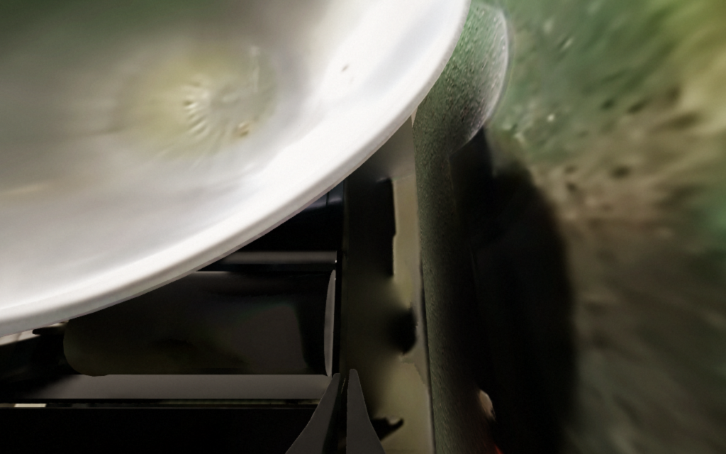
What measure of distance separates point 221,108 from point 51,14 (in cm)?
12.9

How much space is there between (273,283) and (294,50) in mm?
189

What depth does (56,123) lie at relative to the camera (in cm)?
14.9

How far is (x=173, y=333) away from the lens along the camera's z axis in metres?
0.12

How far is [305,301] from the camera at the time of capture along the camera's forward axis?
130 millimetres

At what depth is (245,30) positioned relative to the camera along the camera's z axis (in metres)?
0.20

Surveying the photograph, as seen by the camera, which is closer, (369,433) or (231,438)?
(369,433)

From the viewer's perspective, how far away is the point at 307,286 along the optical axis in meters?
0.14

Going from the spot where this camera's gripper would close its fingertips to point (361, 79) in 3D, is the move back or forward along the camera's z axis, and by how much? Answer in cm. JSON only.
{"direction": "forward", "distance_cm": 2.1}

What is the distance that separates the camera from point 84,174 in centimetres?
13.6

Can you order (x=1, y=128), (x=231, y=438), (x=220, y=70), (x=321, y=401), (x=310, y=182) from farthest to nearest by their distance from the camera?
1. (x=220, y=70)
2. (x=1, y=128)
3. (x=231, y=438)
4. (x=321, y=401)
5. (x=310, y=182)

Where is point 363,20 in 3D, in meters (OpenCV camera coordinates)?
(0.000, -0.142, 0.152)

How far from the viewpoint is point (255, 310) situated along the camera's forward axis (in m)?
0.13

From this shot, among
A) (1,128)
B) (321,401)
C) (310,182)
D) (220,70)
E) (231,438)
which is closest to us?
(310,182)

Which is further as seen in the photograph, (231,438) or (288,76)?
(288,76)

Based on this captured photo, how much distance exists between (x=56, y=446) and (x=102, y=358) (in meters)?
0.04

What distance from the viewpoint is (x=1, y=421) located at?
12.0cm

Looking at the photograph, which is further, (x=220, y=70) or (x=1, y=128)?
(x=220, y=70)

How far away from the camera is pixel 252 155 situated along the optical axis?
15.1 centimetres

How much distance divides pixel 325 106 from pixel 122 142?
0.491 ft

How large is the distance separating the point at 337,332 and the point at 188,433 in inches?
3.53

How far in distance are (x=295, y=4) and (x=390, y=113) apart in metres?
0.20

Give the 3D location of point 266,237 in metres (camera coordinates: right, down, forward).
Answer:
(-0.070, 0.008, 0.159)

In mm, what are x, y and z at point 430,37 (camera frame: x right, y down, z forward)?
(27, -76, 88)

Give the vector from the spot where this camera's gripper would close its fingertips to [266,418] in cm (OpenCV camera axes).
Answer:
(-4.4, 2.5, 0.7)

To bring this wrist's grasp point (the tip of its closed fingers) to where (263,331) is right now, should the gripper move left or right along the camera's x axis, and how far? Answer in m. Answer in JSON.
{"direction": "left", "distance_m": 0.047}

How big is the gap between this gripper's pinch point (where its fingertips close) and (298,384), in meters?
0.06
